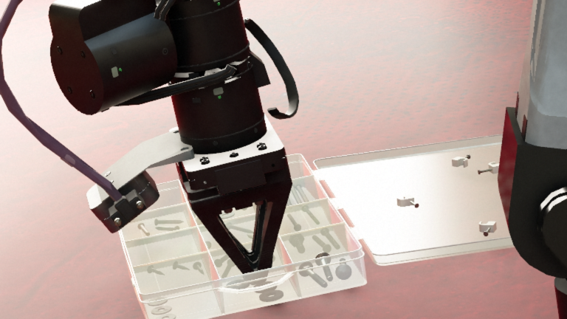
The 3D distance between pixel 106,232 and pixel 510,224 comes to sixty-three centimetres.
The distance separating pixel 343,58 and pixel 441,1 is roughly twenty centimetres.
A straight line from pixel 259,114 to pixel 71,75 would be thirteen centimetres long.
From the lens, pixel 71,75 is about one hundred thirty-one centimetres away.
Seen from the camera, pixel 57,44 lies at a depth of one hundred thirty-one centimetres.
Looking at pixel 106,232 and pixel 343,58, what sits nearer the lens is pixel 106,232.
